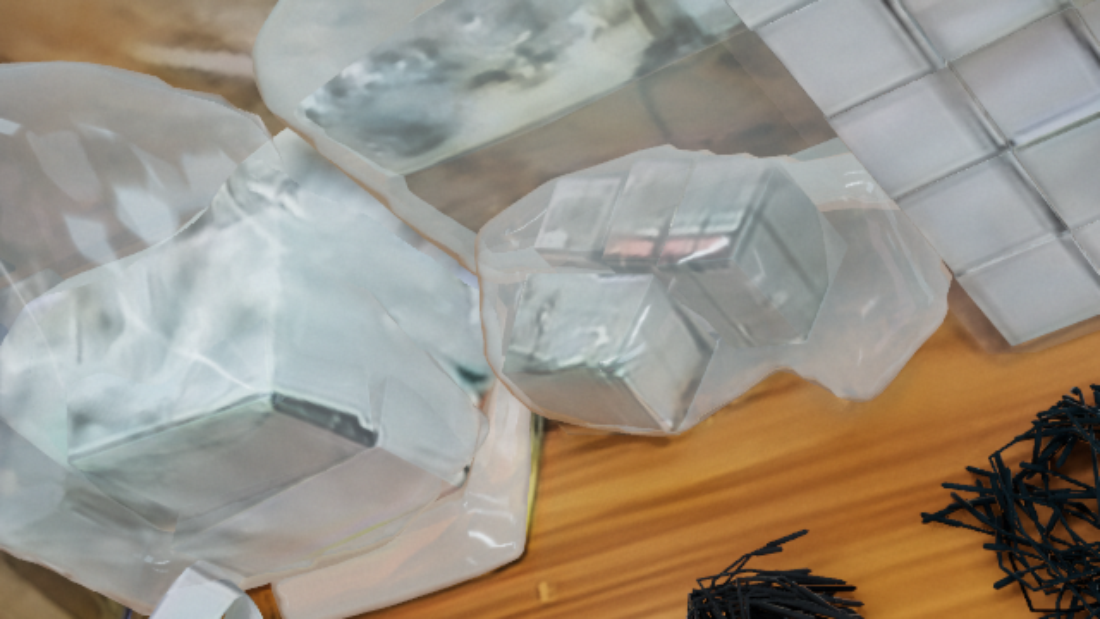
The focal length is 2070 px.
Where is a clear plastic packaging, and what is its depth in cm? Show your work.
Location: (805, 277)
Opposite edges: (687, 168), (728, 403)
Size in the image = √((728 - 687)² + (403 - 168)²) = 239 px
Actual size ≈ 8.6 cm
Distance = focal length × actual size / size in the image = 2070 × 8.6 / 239 = 74.5 cm
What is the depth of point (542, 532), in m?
0.779
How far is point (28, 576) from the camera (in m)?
0.852
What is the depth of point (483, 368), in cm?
81.1
